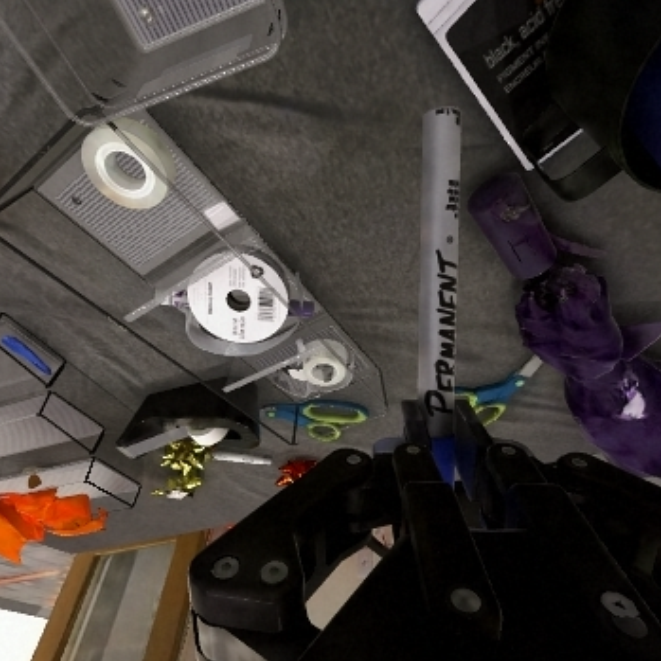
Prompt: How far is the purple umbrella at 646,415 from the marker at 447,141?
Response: 0.384 m.

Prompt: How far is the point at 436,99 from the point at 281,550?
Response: 0.275 m.

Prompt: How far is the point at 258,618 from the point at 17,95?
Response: 0.335 m.

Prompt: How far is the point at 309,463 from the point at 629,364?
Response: 0.408 m.

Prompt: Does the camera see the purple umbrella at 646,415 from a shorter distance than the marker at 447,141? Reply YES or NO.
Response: NO.

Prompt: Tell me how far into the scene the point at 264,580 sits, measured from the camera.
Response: 0.077 m.

